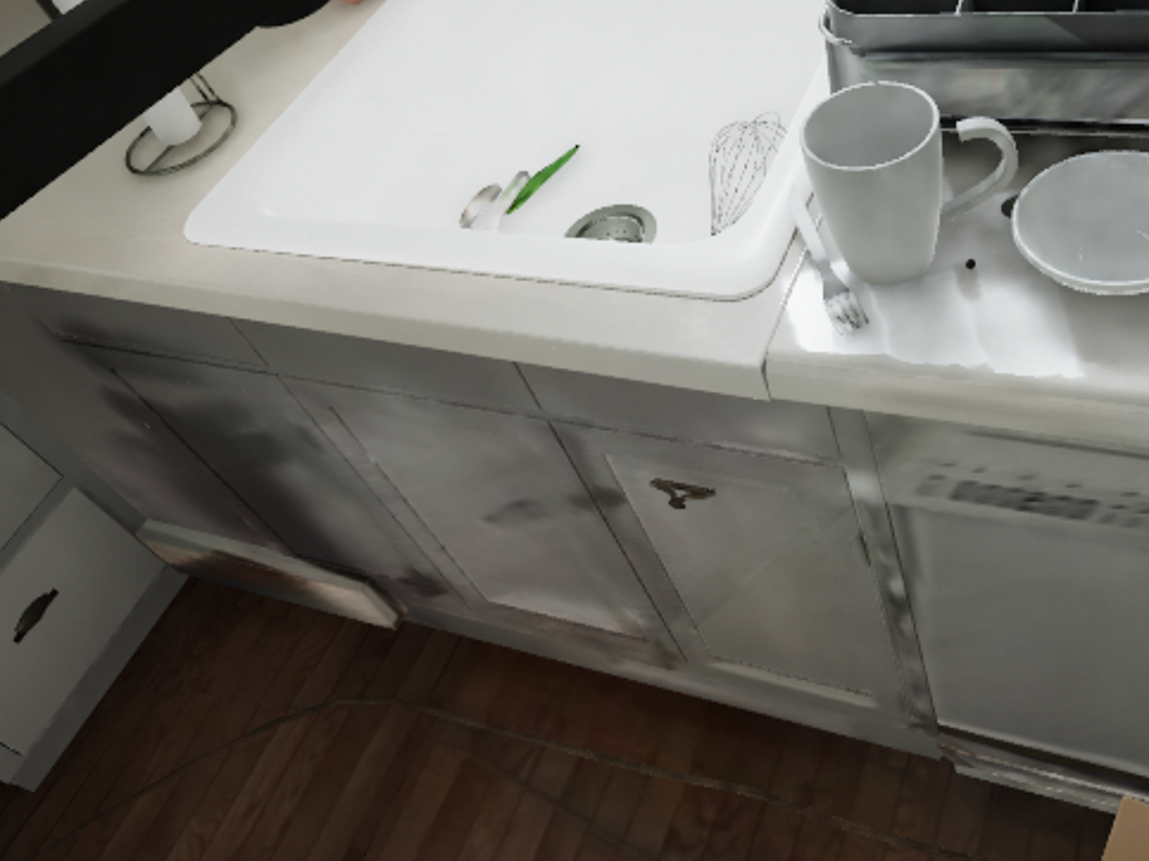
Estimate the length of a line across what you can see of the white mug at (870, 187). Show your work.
Real size ≈ 14.8 cm
Edge pixels: (870, 83), (870, 284)
Size in the image = 284 - 83 = 201 px
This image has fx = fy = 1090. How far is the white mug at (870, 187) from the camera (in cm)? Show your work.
Distance from the camera = focal length · real size / size in the image = 1090 · 14.8 / 201 = 80.3 cm
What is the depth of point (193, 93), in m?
1.286
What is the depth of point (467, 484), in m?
1.244
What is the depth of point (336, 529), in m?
1.513
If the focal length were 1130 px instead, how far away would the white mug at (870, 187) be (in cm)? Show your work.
Distance from the camera = focal length · real size / size in the image = 1130 · 14.8 / 201 = 83.2 cm
